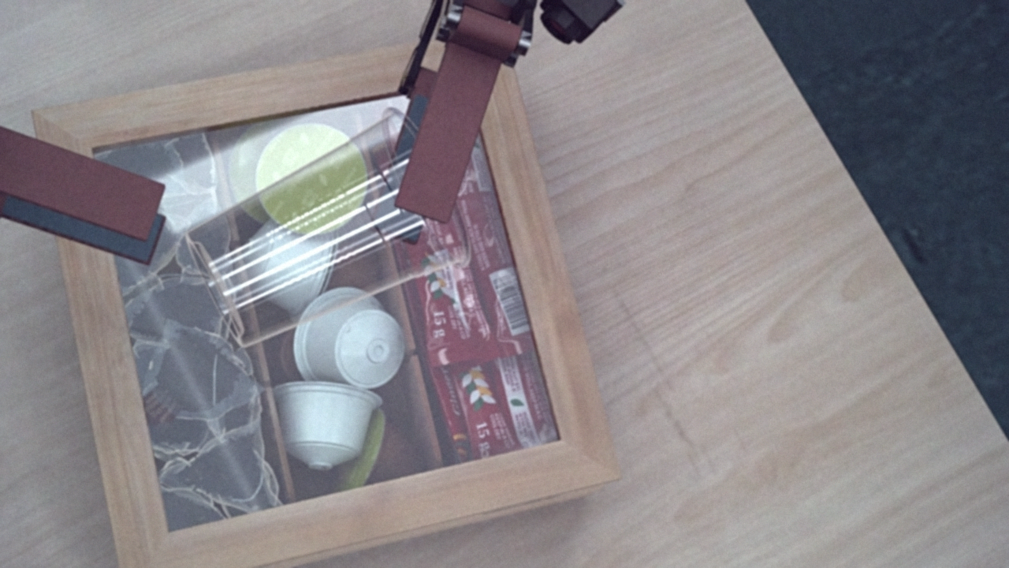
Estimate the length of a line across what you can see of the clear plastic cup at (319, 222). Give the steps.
Real span ≈ 5.5 cm
Edges: (292, 172), (361, 299)
Apparent span = sqrt((361 - 292)^2 + (299 - 172)^2) = 145 px
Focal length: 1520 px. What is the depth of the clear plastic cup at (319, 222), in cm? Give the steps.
Depth = focal length * real span / apparent span = 1520 * 5.5 / 145 = 57.7 cm
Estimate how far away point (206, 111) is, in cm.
71.8
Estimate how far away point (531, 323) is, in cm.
71.6
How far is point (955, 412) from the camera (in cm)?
82.6
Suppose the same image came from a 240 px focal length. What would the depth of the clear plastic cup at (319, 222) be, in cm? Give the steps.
Depth = focal length * real span / apparent span = 240 * 5.5 / 145 = 9.1 cm
